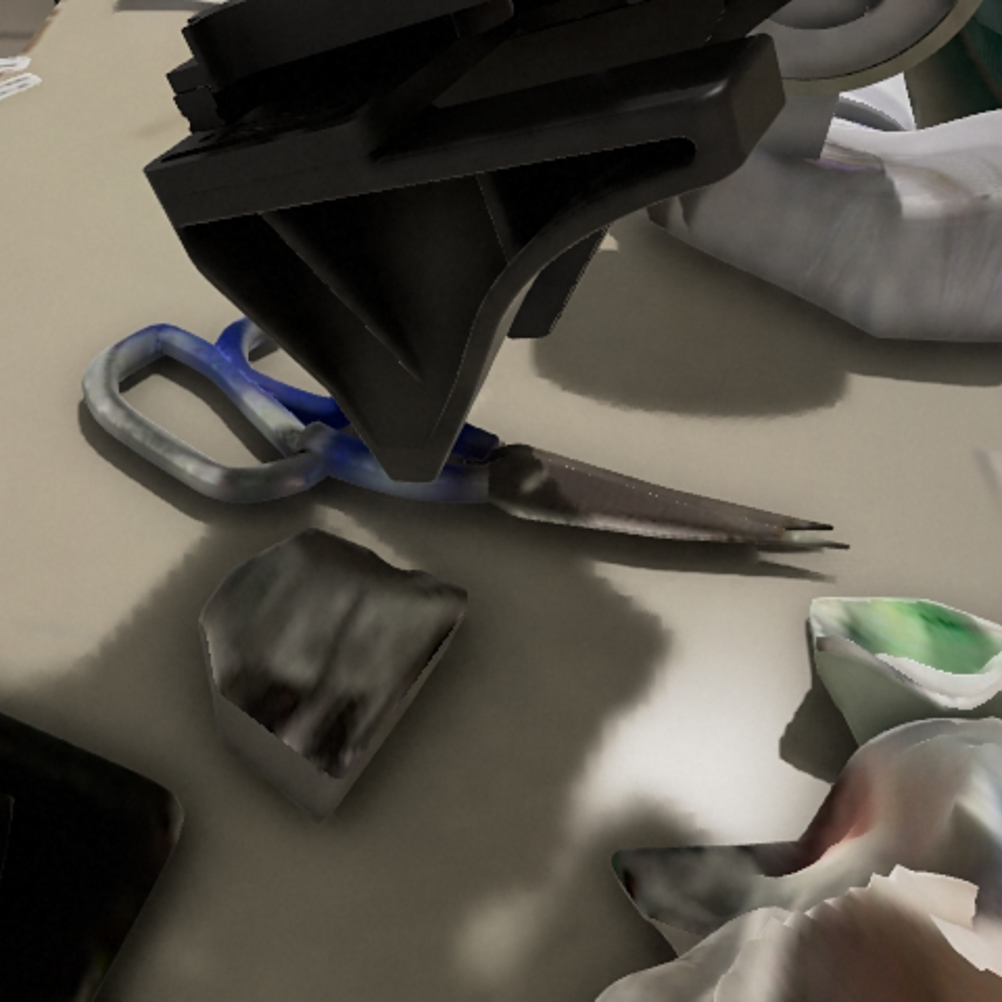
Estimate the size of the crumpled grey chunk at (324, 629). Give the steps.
Actual span ~ 5.1 cm
Edges: (233, 757), (378, 555)
Apparent span = sqrt((378 - 233)**2 + (757 - 555)**2) = 249 px
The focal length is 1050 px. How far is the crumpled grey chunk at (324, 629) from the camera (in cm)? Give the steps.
Depth = focal length * actual span / apparent span = 1050 * 5.1 / 249 = 21.5 cm
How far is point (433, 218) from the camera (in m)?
0.172
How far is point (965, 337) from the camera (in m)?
0.292
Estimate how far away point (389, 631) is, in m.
0.213
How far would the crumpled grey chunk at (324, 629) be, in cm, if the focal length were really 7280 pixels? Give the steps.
Depth = focal length * actual span / apparent span = 7280 * 5.1 / 249 = 149.1 cm
